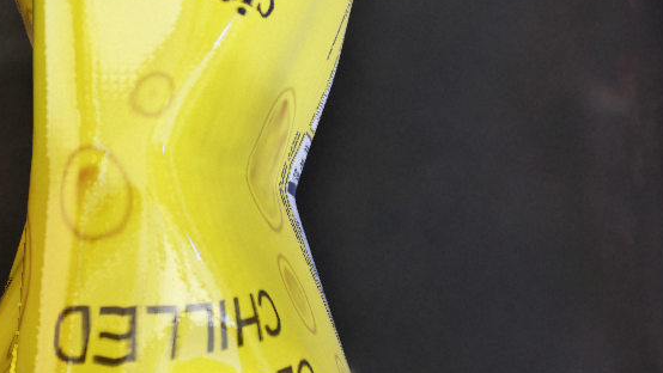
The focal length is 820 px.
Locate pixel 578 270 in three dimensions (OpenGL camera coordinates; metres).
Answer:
(0.044, -0.015, -0.151)

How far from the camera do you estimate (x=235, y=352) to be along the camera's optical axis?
77 mm

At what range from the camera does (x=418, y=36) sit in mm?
156

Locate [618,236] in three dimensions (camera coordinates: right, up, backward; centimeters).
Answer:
(5.2, -0.9, -15.2)

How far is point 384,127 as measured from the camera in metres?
0.15

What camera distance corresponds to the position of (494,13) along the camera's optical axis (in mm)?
157

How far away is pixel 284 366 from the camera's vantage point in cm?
8.3

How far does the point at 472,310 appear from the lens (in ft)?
0.49

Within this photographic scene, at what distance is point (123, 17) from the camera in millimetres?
72

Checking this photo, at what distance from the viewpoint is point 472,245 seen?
0.15 meters

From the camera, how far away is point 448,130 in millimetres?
153
